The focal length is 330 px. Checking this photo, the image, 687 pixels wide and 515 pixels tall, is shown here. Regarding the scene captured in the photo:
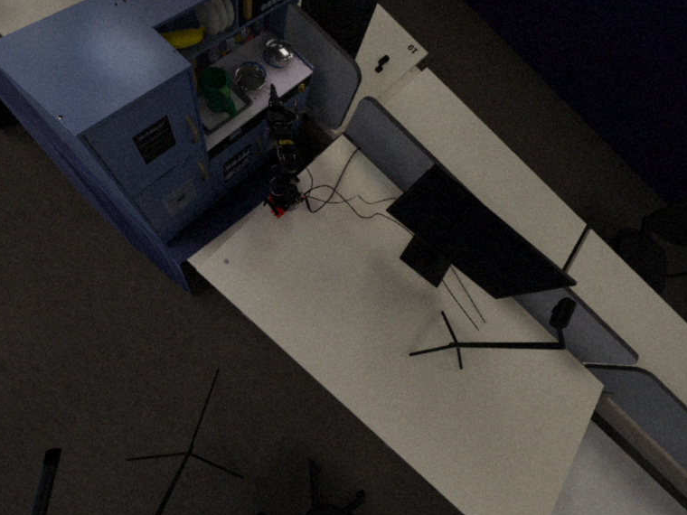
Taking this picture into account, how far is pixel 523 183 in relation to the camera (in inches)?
80.60

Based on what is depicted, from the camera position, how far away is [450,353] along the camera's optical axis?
1302 mm

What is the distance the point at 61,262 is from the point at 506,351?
93.85 inches

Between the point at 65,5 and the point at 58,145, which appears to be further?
the point at 65,5

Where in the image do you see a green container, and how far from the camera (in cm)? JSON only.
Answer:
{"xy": [210, 100], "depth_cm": 103.8}

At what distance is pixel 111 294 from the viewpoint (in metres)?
1.927

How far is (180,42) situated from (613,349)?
185.7 centimetres

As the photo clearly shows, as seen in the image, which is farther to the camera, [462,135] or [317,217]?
[462,135]

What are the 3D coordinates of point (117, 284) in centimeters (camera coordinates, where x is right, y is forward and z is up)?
(-133.6, 194.7, -15.7)

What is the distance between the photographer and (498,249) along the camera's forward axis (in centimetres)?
102.9

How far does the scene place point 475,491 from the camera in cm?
119.9

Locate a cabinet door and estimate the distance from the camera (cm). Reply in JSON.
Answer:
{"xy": [143, 125], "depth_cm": 76.0}

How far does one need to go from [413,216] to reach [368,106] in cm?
48.2

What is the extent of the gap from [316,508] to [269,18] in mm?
2085

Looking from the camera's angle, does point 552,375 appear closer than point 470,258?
No

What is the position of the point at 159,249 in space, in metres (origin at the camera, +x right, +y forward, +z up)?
(-0.855, 1.536, 0.036)

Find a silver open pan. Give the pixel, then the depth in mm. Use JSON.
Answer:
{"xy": [254, 77], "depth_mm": 1174}

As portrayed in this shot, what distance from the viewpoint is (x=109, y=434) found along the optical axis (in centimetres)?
176.9

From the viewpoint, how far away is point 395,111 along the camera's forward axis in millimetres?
1900

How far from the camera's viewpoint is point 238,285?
3.735 feet
